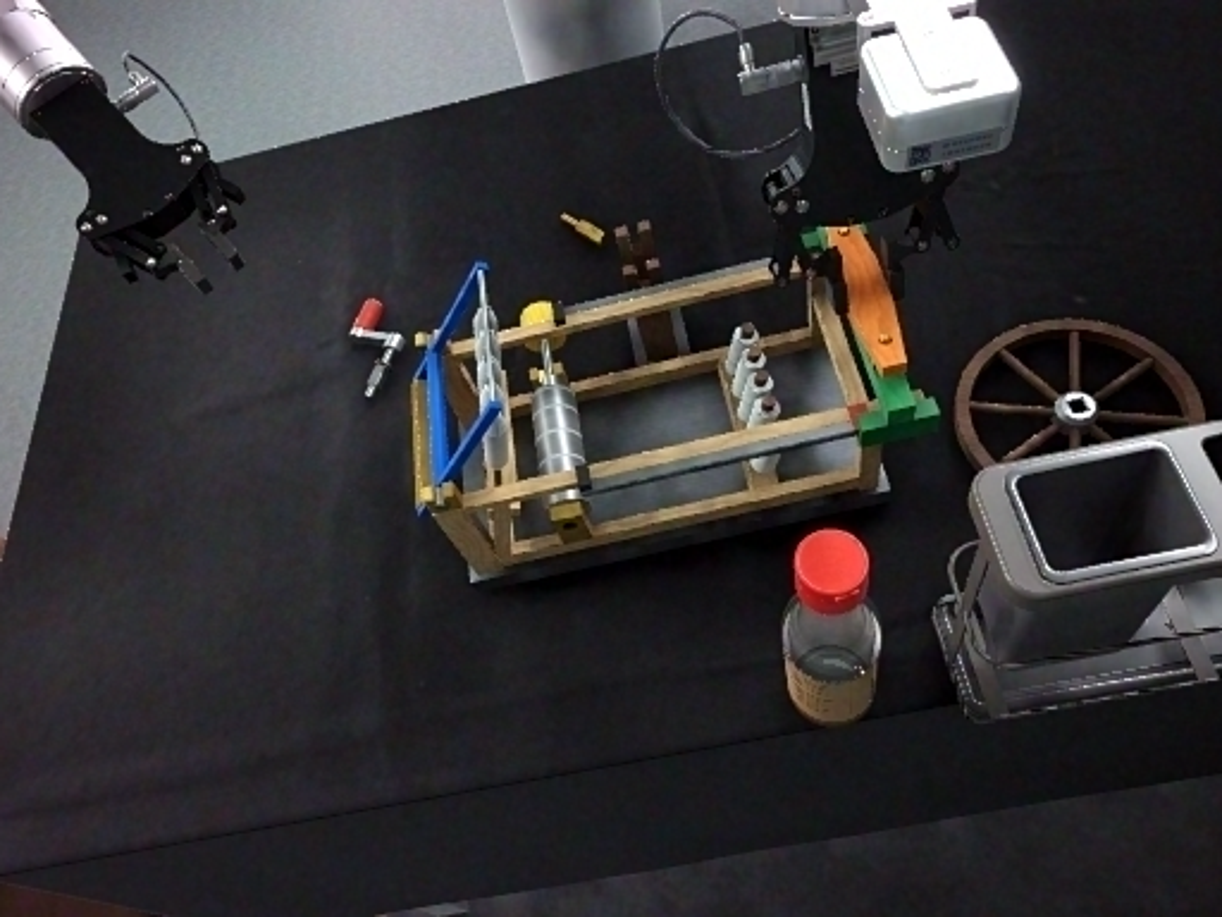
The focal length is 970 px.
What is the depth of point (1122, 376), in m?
0.58
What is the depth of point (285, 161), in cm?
86.1
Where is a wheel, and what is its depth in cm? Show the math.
Position in the image: (1077, 414)
Edges: (955, 408), (1174, 360)
Span in the image = √((1174 − 955)² + (408 − 360)²) = 224 px
Real span ≈ 13.0 cm
Depth = focal length × real span ÷ span in the image = 970 × 13.0 ÷ 224 = 56.3 cm
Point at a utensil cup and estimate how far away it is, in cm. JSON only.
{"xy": [1063, 507], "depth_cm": 41.2}
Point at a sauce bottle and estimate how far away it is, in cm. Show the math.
Position in the image: (843, 684)
Edges: (781, 629), (882, 629)
Span in the image = 882 − 781 = 101 px
Real span ≈ 4.6 cm
Depth = focal length × real span ÷ span in the image = 970 × 4.6 ÷ 101 = 44.2 cm
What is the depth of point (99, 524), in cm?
69.1
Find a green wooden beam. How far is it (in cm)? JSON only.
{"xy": [893, 402], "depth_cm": 48.2}
